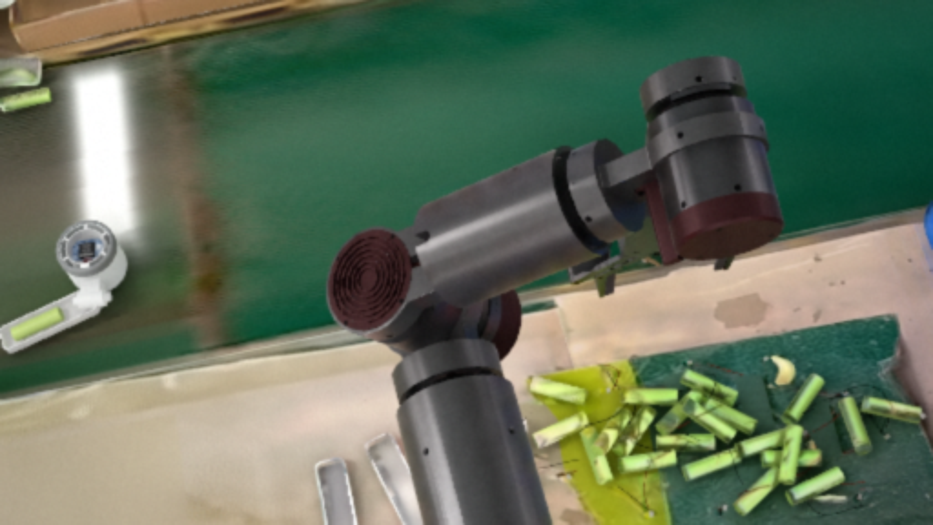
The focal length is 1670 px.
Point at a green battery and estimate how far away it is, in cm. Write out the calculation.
Position in the image: (791, 432)
Edge pixels: (785, 484), (795, 424)
Size in the image = √((795 - 785)² + (484 - 424)²) = 61 px
Physical size ≈ 5.5 cm
Depth = focal length × physical size / size in the image = 1670 × 5.5 / 61 = 150.6 cm
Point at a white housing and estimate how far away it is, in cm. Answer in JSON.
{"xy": [102, 256], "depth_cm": 162.9}
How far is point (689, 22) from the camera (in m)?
1.76
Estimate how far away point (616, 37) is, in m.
1.76
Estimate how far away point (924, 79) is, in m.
1.70
